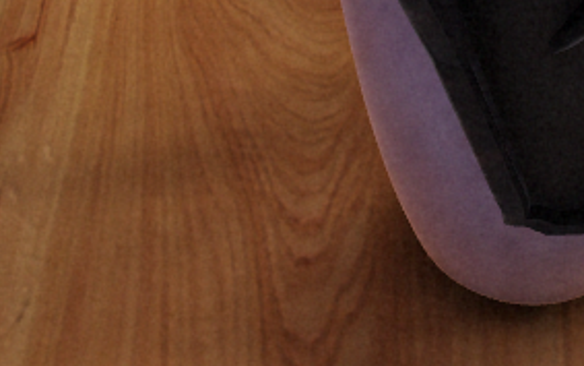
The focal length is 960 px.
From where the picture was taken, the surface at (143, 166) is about 10.2 inches away.
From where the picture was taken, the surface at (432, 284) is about 8.8 inches away.
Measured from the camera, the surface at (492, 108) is 4.3 inches away.
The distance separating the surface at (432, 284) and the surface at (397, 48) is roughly 3.3 inches.
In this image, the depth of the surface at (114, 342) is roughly 8.9 inches.
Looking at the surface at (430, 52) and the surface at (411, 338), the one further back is the surface at (411, 338).
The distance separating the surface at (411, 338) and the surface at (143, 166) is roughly 3.5 inches.
